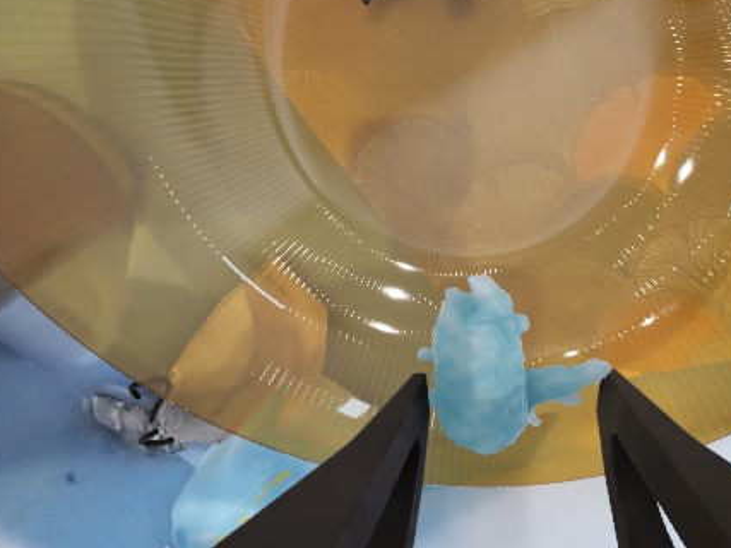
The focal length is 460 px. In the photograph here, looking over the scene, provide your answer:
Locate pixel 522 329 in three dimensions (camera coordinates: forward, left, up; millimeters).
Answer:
(88, -33, -11)

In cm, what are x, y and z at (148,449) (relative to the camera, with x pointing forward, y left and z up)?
(35.9, 13.7, -12.0)

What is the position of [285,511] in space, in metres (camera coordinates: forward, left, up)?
(0.067, 0.009, -0.032)

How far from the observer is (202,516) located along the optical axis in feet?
1.012

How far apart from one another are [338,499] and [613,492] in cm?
6.2

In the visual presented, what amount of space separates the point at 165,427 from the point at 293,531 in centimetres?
29.6

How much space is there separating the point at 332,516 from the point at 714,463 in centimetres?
5.6

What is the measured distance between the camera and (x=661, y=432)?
0.220 feet

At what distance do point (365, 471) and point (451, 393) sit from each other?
29 millimetres

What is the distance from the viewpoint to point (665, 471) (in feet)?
0.200

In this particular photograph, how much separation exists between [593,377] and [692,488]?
0.140ft

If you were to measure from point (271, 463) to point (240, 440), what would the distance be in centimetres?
3.4

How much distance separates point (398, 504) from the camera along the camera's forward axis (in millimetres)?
98

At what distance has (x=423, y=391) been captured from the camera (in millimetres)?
109

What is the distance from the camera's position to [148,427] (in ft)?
1.109

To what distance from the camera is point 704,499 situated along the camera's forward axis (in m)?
0.051

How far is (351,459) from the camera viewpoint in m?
0.077

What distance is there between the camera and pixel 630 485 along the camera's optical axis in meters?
0.084
